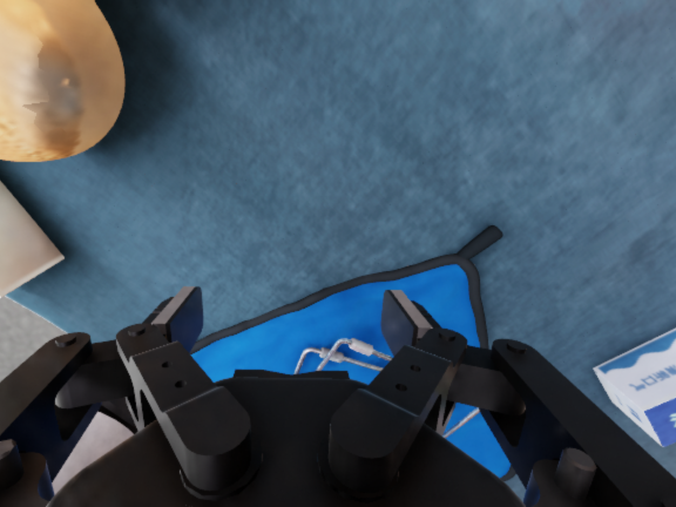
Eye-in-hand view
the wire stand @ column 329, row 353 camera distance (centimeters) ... 26.0
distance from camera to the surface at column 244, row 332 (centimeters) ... 26.9
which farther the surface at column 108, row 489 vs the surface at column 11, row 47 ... surface at column 11, row 47
